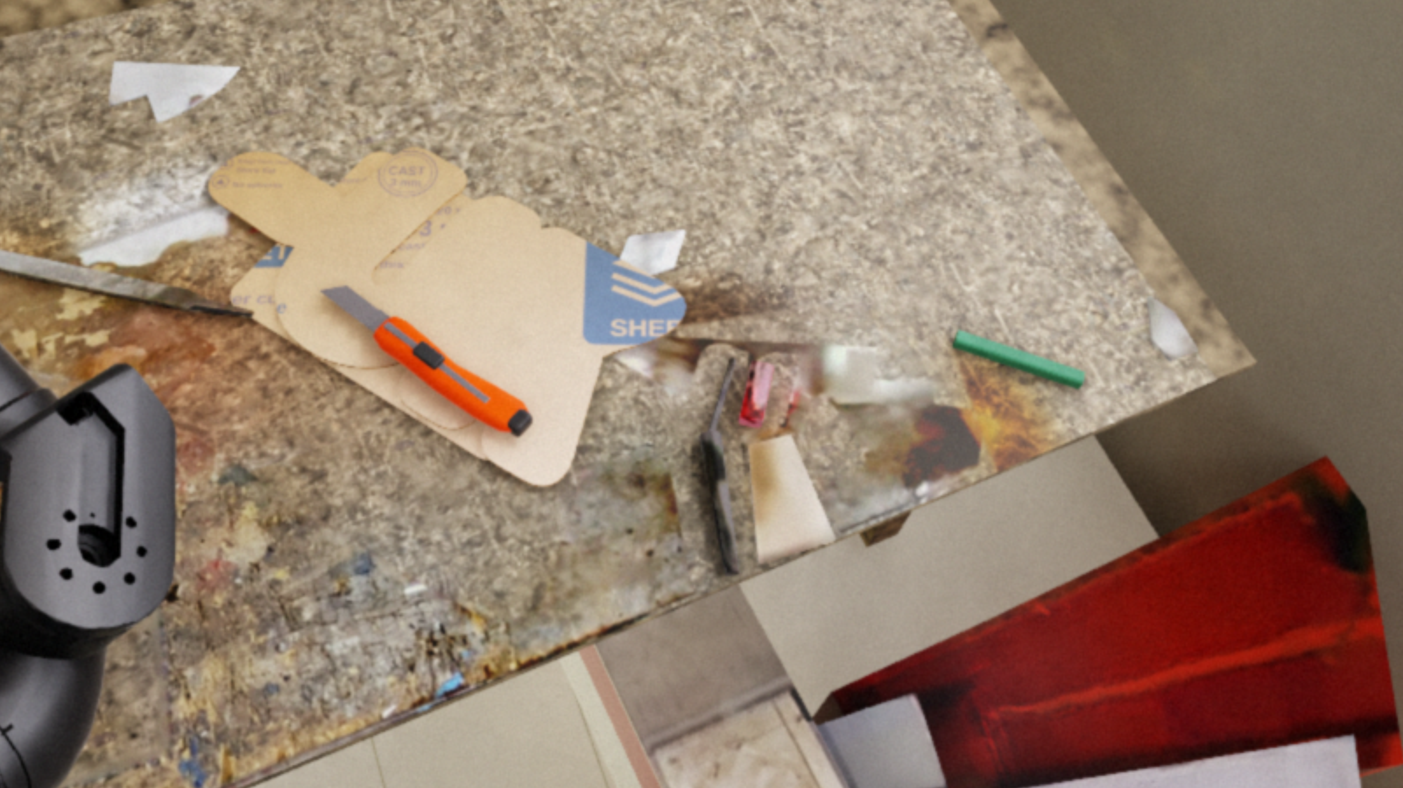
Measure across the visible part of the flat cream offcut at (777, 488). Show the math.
Real size ≈ 9.7 cm
Opposite edges: (763, 441), (797, 553)
Size in pixels = √((797 − 763)² + (553 − 441)²) = 117 px
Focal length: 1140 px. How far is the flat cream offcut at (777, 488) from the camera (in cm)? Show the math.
Depth = focal length × real size / size in pixels = 1140 × 9.7 / 117 = 94.5 cm
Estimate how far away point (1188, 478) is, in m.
1.879
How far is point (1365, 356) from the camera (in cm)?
145.6
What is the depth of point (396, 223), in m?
1.033
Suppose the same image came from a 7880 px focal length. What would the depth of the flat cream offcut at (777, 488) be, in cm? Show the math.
Depth = focal length × real size / size in pixels = 7880 × 9.7 / 117 = 653.3 cm
